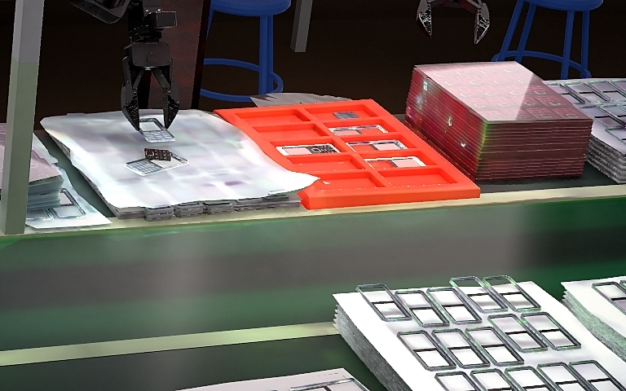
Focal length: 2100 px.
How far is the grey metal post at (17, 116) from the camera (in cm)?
381.1
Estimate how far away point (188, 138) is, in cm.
420.9
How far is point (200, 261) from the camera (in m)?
3.766
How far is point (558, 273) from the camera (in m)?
3.932
